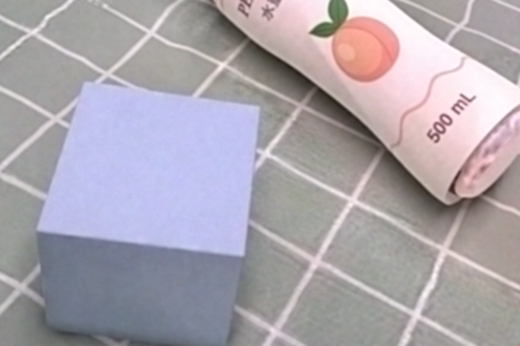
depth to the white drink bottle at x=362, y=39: 37.8 centimetres.
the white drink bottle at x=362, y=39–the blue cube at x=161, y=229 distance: 15.0 centimetres.
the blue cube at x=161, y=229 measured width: 6.9 centimetres.
